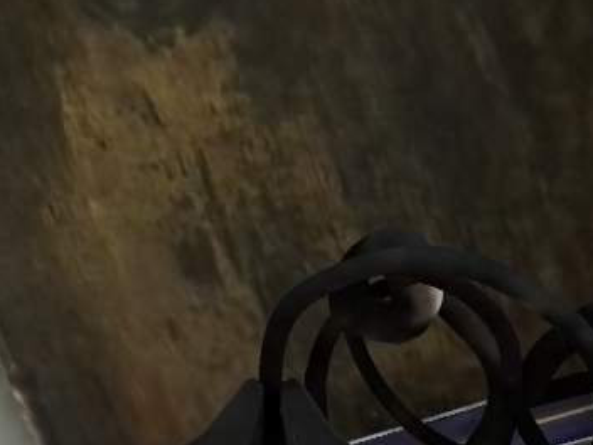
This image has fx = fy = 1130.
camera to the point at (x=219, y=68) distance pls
Relative to the camera, the point at (x=219, y=68) sits at a depth of 310 mm.
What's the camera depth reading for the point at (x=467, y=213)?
The point at (x=467, y=213) appears at a camera distance of 299 mm.
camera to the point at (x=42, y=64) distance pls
From the viewpoint of this photo, the point at (x=42, y=64) is 332 mm away.
